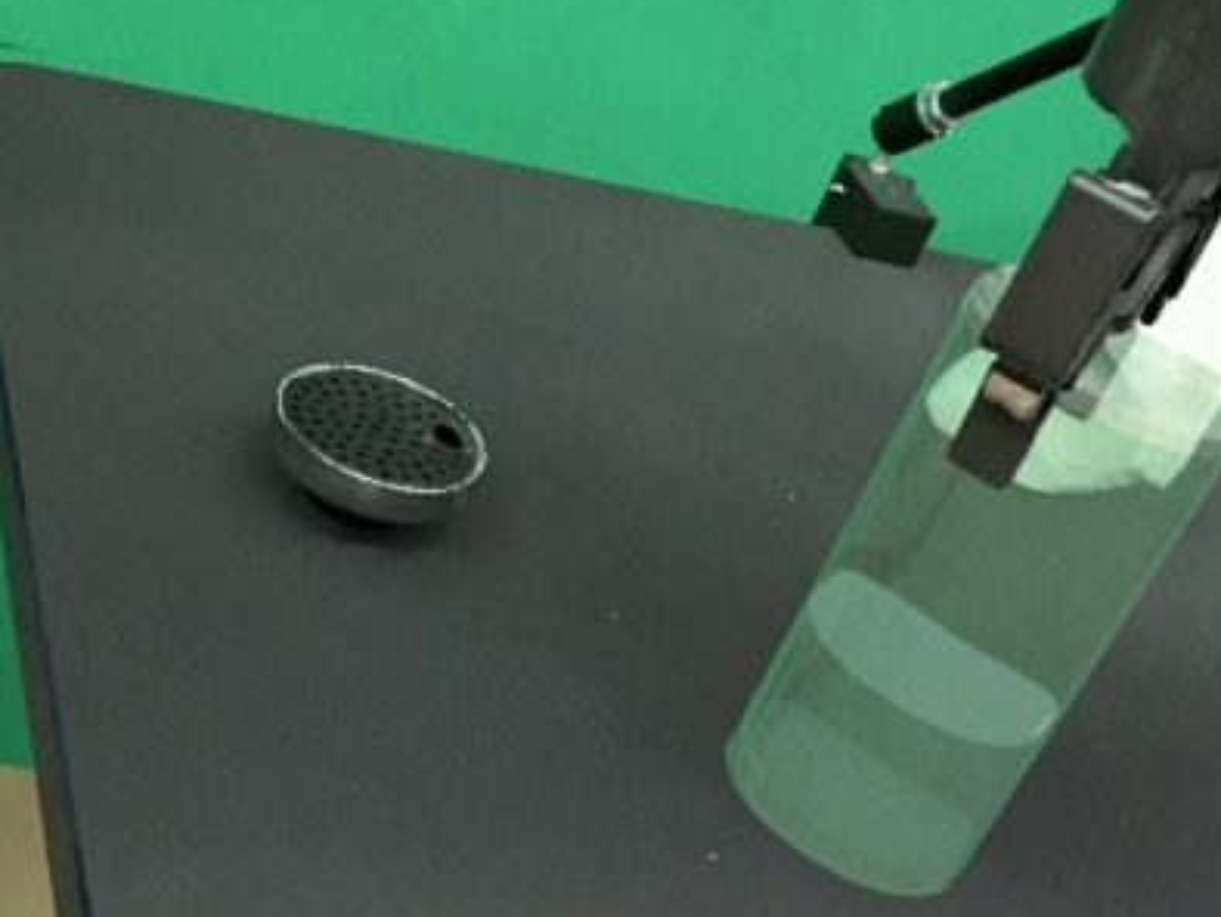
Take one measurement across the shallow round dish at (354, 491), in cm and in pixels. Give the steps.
Actual size ~ 8.4 cm
Edges: (273, 417), (473, 484)
Apparent size = sqrt((473 - 273)**2 + (484 - 417)**2) = 211 px
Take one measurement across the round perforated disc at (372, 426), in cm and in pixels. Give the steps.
Actual size ~ 8.2 cm
Edges: (282, 397), (475, 461)
Apparent size = sqrt((475 - 282)**2 + (461 - 397)**2) = 203 px
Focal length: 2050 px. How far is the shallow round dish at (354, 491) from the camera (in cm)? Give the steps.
Depth = focal length * actual size / apparent size = 2050 * 8.4 / 211 = 81.6 cm
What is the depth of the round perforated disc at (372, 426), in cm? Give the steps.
Depth = focal length * actual size / apparent size = 2050 * 8.2 / 203 = 82.8 cm
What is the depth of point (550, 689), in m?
0.783
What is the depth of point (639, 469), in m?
0.950
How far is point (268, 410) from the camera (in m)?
0.883
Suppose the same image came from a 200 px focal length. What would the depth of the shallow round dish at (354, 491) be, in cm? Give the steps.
Depth = focal length * actual size / apparent size = 200 * 8.4 / 211 = 8.0 cm
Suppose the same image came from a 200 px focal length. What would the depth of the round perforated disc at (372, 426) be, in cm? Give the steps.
Depth = focal length * actual size / apparent size = 200 * 8.2 / 203 = 8.1 cm
